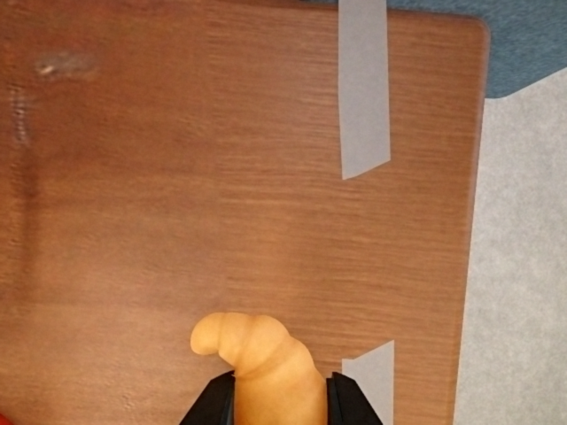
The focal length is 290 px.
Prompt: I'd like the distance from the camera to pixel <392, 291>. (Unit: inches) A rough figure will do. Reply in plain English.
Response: Roughly 7 inches.

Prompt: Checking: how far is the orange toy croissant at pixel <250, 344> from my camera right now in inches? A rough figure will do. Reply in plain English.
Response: Depth: 4 inches.

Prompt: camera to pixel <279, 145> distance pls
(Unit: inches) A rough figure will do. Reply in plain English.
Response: Approximately 7 inches.

